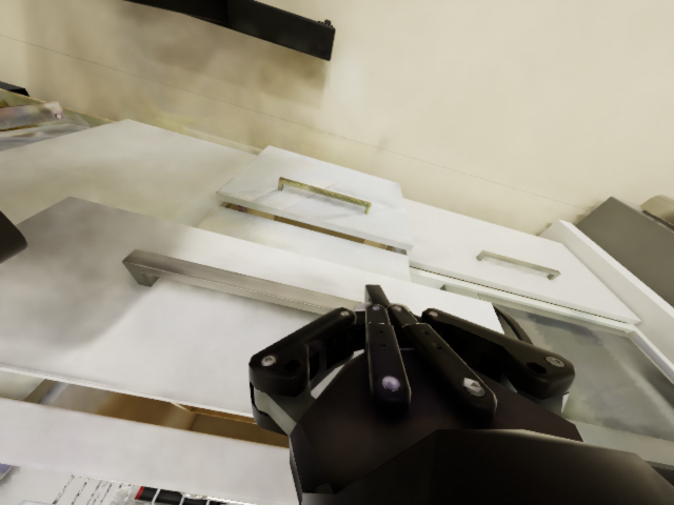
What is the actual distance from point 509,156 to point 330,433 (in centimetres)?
98.9

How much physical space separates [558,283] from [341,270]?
737mm

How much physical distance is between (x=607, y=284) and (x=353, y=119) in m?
0.954

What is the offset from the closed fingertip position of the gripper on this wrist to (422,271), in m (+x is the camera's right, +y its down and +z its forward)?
(0.186, 0.014, 0.371)

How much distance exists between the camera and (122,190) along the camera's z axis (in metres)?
0.462

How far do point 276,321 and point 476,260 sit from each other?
60.6 cm

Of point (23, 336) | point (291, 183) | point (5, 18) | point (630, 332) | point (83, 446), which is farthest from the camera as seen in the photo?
point (5, 18)

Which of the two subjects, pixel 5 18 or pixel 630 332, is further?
pixel 5 18

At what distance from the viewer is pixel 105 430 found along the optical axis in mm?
198

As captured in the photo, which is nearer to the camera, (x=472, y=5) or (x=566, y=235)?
(x=472, y=5)

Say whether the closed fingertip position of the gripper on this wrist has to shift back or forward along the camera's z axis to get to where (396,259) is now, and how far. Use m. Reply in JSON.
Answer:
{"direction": "forward", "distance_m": 0.337}

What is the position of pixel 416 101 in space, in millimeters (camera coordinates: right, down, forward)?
(248, -471, 678)

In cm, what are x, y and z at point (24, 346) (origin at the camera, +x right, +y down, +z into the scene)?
(-18.9, 5.7, 13.1)

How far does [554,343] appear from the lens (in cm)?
48.5

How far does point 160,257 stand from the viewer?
0.160 meters

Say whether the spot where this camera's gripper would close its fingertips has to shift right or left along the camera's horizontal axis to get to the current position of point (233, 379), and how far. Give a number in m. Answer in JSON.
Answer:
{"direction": "left", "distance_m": 0.096}

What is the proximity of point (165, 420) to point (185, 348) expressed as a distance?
543 mm

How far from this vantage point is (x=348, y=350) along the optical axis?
116 mm

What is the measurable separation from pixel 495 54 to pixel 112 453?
1.030 metres

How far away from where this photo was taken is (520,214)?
88.6 cm

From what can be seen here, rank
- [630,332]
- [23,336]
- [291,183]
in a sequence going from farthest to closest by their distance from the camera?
[630,332] > [291,183] > [23,336]

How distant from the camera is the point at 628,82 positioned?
0.598 m

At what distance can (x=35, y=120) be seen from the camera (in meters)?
0.221

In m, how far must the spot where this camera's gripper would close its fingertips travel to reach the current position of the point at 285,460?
0.190

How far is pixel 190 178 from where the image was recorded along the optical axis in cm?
55.1

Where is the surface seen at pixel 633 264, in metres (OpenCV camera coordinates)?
(0.916, 0.037, 0.672)
